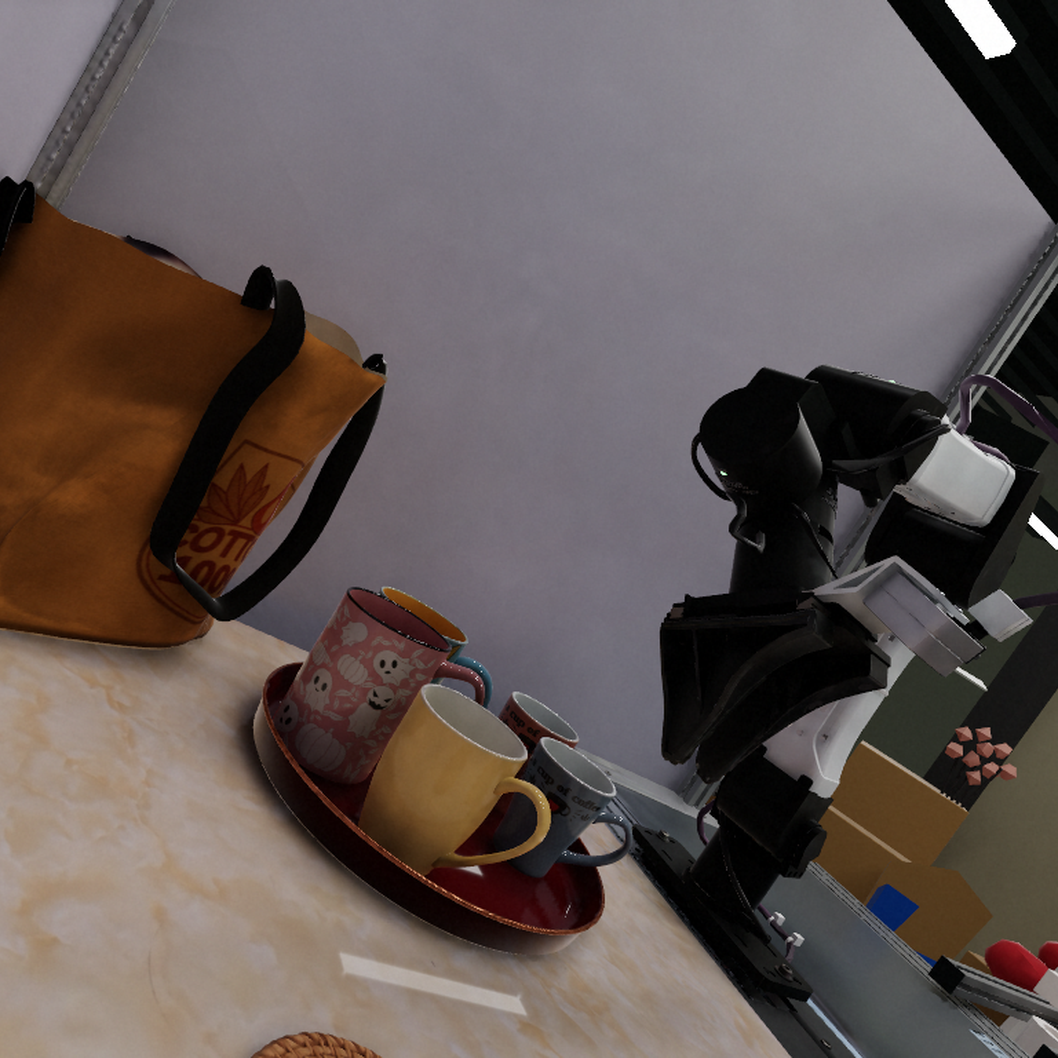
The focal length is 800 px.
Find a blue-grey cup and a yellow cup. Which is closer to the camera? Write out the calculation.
Blue-grey cup: at (551, 769), depth ≈ 59.2 cm
Yellow cup: at (409, 794), depth ≈ 48.8 cm
Depths: 48.8 < 59.2
Closer to the camera: yellow cup
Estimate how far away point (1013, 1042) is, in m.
0.96
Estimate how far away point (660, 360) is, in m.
0.93
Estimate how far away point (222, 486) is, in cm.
56.2
